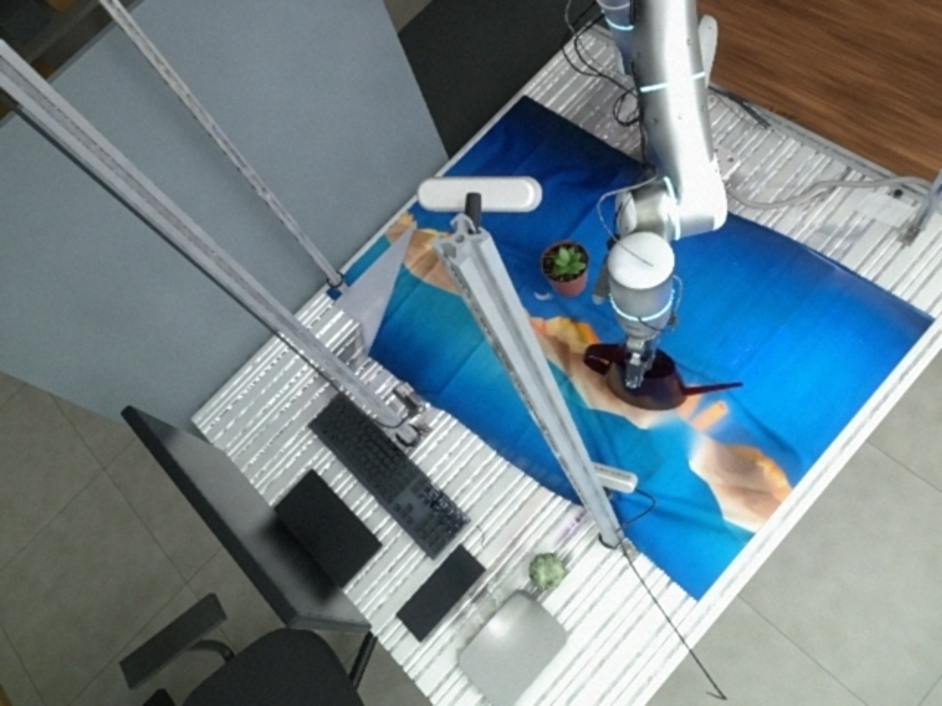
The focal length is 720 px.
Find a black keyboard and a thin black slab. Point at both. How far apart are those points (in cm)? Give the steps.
Black keyboard: at (436, 524), depth ≈ 155.0 cm
Thin black slab: at (414, 614), depth ≈ 150.1 cm
Difference across the image ≈ 18.1 cm
Depth difference = 155.0 - 150.1 = 4.9 cm
Total distance = sqrt(difference across the image^2 + depth difference^2) = sqrt(18.1^2 + 4.9^2) = 18.8 cm
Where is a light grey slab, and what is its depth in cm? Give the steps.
Position in the image: (514, 647)
Edges: (478, 688), (547, 611)
Span in pixels = sqrt((547 - 478)^2 + (688 - 611)^2) = 103 px
Actual span ≈ 19.9 cm
Depth = focal length * actual span / span in pixels = 720 * 19.9 / 103 = 139.1 cm
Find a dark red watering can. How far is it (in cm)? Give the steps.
Position in the image: (655, 387)
Edges: (646, 410), (668, 356)
Span in pixels = sqrt((668 - 646)^2 + (410 - 356)^2) = 58 px
Actual span ≈ 12.7 cm
Depth = focal length * actual span / span in pixels = 720 * 12.7 / 58 = 157.7 cm
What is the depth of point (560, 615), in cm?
143.8
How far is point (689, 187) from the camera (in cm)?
111.1
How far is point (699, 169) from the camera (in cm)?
110.2
